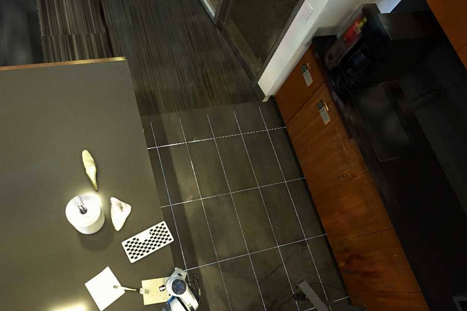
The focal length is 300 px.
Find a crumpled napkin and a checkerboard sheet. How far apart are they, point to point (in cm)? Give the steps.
Crumpled napkin: at (119, 216), depth: about 172.8 cm
Checkerboard sheet: at (144, 247), depth: about 171.0 cm
Offset in the image plane: about 22.8 cm
Depth offset = 172.8 - 171.0 = 1.8 cm
Straight-line distance = sqrt(offset in the image plane^2 + depth offset^2) = sqrt(22.8^2 + 1.8^2) = 22.9 cm
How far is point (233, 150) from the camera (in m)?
3.067
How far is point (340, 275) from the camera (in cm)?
284.1
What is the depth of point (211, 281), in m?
2.624
